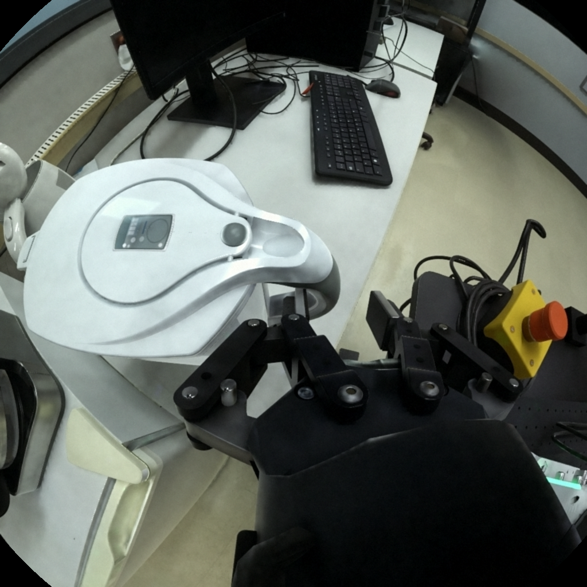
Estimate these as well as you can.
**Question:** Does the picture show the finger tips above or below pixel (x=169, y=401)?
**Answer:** above

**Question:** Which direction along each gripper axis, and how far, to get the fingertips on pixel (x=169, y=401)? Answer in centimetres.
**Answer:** left: 21.3, then down: 20.9, then forward: 8.9

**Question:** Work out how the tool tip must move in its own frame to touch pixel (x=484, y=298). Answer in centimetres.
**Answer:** right: 20.2, then down: 3.7, then forward: 8.3

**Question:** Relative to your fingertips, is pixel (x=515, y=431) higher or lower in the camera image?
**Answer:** lower

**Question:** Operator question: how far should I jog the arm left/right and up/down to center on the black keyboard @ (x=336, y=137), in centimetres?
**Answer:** right: 5.7, then up: 17.7

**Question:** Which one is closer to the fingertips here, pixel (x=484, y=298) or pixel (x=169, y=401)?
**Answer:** pixel (x=484, y=298)

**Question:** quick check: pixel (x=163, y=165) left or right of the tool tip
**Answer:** left

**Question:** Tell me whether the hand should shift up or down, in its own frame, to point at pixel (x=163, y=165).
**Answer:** up

